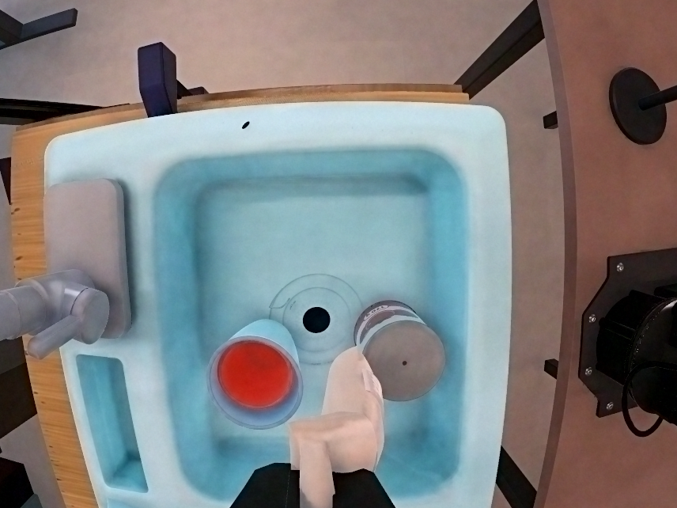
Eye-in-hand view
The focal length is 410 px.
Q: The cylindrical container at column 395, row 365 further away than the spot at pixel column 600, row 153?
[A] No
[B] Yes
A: A
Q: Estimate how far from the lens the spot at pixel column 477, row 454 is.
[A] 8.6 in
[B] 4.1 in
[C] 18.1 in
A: A
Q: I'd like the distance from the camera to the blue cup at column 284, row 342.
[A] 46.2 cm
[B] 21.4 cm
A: B
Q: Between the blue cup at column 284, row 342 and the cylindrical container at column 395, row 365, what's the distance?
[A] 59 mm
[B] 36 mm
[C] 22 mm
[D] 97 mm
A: A
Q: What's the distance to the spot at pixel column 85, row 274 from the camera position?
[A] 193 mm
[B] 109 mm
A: A
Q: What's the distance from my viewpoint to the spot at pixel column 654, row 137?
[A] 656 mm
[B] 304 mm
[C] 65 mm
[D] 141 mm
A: B
